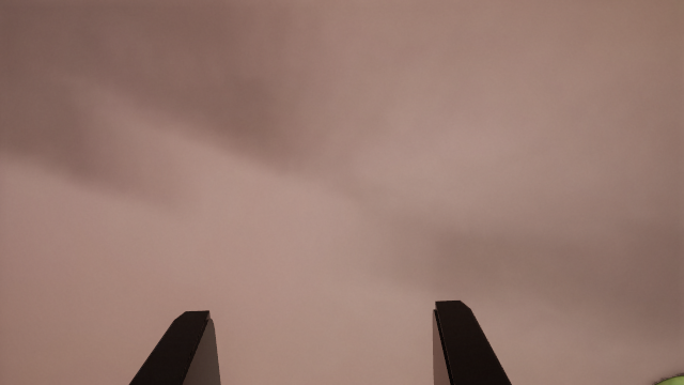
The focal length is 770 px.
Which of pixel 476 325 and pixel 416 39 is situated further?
pixel 416 39

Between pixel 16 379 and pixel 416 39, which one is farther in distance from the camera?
pixel 16 379

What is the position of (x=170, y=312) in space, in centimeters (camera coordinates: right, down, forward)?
(-5.3, 3.7, 23.7)

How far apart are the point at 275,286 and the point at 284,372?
30mm

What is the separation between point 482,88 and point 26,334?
15.8 cm

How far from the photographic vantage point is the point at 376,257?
233 mm

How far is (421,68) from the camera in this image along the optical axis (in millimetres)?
218

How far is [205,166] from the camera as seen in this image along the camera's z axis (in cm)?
22.5

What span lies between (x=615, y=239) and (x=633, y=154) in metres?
0.03

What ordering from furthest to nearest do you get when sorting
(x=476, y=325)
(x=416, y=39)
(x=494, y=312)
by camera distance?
(x=494, y=312), (x=416, y=39), (x=476, y=325)

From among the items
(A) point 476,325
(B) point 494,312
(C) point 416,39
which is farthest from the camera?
(B) point 494,312

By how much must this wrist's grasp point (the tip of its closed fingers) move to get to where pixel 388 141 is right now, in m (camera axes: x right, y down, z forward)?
(0.017, -0.049, 0.056)

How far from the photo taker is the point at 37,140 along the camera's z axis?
0.22 m

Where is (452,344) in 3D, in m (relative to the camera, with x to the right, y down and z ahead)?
(0.021, 0.028, 0.142)

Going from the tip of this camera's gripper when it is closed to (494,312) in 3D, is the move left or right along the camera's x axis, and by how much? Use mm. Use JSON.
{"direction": "right", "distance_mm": 51}

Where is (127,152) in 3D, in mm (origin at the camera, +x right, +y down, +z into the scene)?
(-62, -12, 223)

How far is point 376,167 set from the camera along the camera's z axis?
0.23 metres

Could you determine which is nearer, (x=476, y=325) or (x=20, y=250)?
(x=476, y=325)

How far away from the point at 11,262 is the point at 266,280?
77 mm

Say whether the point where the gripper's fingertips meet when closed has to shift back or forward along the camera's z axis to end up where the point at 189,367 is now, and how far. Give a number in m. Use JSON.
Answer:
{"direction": "back", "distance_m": 0.027}

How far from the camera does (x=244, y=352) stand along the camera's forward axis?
24.1cm

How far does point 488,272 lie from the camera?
0.23m

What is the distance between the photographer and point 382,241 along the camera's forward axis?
232 mm

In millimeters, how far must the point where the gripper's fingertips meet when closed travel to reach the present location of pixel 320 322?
72

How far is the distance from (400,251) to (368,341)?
0.03 m

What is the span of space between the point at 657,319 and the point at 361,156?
10.7cm

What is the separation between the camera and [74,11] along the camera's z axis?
21.2 centimetres
